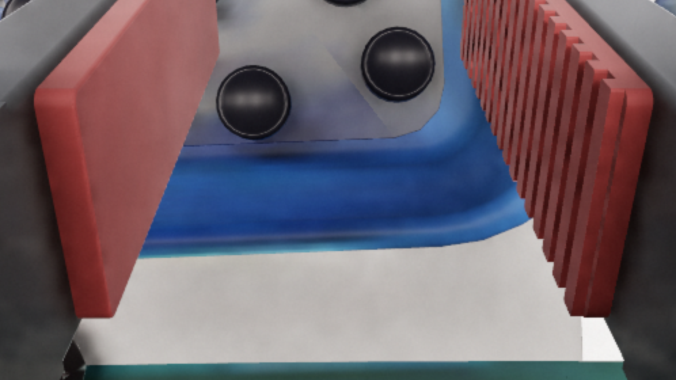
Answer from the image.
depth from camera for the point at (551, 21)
Roughly 0.072 m from the viewpoint.
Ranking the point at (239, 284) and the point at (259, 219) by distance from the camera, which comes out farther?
That would be the point at (239, 284).
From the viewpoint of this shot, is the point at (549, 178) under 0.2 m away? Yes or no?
yes
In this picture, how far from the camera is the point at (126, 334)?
Its depth is about 0.176 m.
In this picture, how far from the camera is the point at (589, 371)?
Looks like 0.179 m.
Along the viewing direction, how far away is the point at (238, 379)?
Looks like 0.178 m.
